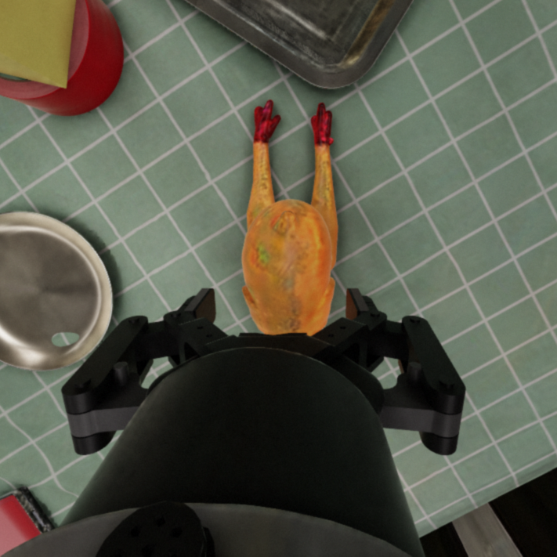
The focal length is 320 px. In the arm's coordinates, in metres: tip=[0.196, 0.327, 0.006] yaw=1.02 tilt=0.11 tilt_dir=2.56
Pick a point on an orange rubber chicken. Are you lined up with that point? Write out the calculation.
Orange rubber chicken: pixel (298, 240)
Going straight down, the gripper lands at: (281, 295)
Gap right in the image ≈ 0.011 m
Gap up in the image ≈ 0.039 m
Image right, in the arm's axes = (cos(yaw), sin(yaw)) = (cos(1.02), sin(1.02)) = (0.523, 0.852)
Image up, in the arm's axes = (-sin(yaw), cos(yaw)) = (-0.852, 0.523)
Move = gap right · image right + gap up · image up = 0.011 · (0.523, 0.852) + 0.039 · (-0.852, 0.523) = (-0.027, 0.030) m
Target = tip + move = (0.196, 0.327) + (-0.027, 0.030) = (0.169, 0.357) m
Length of the move = √((-0.027)² + 0.030²) = 0.040 m
Lined up (within 0.02 m)? 0.040 ≥ 0.02, so no
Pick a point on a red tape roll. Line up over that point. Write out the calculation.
Red tape roll: pixel (95, 53)
Going straight down, the gripper lands at: (281, 295)
Gap right in the image ≈ -0.131 m
Gap up in the image ≈ 0.168 m
Image right, in the arm's axes = (cos(yaw), sin(yaw)) = (cos(1.02), sin(1.02)) = (0.523, 0.852)
Image up, in the arm's axes = (-sin(yaw), cos(yaw)) = (-0.852, 0.523)
Move = gap right · image right + gap up · image up = -0.131 · (0.523, 0.852) + 0.168 · (-0.852, 0.523) = (-0.212, -0.024) m
Target = tip + move = (0.196, 0.327) + (-0.212, -0.024) = (-0.016, 0.303) m
Length of the move = √((-0.212)² + (-0.024)²) = 0.213 m
Lined up before the move (within 0.02 m)? 0.213 ≥ 0.02, so no
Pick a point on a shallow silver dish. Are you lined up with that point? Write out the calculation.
Shallow silver dish: pixel (6, 272)
Going straight down, the gripper lands at: (281, 295)
Gap right in the image ≈ -0.246 m
Gap up in the image ≈ 0.005 m
Image right, in the arm's axes = (cos(yaw), sin(yaw)) = (cos(1.02), sin(1.02)) = (0.523, 0.852)
Image up, in the arm's axes = (-sin(yaw), cos(yaw)) = (-0.852, 0.523)
Move = gap right · image right + gap up · image up = -0.246 · (0.523, 0.852) + 0.005 · (-0.852, 0.523) = (-0.133, -0.207) m
Target = tip + move = (0.196, 0.327) + (-0.133, -0.207) = (0.063, 0.120) m
Length of the move = √((-0.133)² + (-0.207)²) = 0.246 m
Lined up (within 0.02 m)? 0.246 ≥ 0.02, so no
